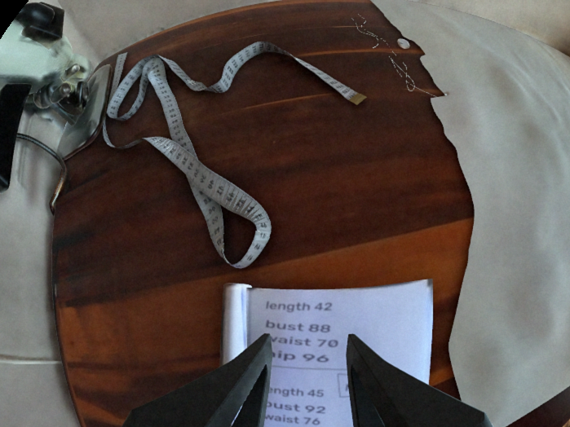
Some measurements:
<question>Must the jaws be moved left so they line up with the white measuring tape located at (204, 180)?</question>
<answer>Yes.</answer>
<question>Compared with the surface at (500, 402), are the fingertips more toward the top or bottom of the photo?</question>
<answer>Top.</answer>
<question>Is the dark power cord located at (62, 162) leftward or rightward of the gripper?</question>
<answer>Left.</answer>
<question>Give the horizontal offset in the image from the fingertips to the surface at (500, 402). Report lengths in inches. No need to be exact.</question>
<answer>Right 7 in.</answer>
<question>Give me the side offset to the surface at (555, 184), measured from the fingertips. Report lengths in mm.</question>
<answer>Right 320 mm.</answer>
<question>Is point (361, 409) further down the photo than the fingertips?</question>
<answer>Yes.</answer>
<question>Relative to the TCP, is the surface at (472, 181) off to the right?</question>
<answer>Yes.</answer>
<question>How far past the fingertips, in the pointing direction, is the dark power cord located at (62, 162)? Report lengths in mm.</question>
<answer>131 mm.</answer>
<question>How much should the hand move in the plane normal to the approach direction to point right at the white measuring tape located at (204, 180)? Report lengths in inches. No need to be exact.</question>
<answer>Left 3 in and up 3 in.</answer>
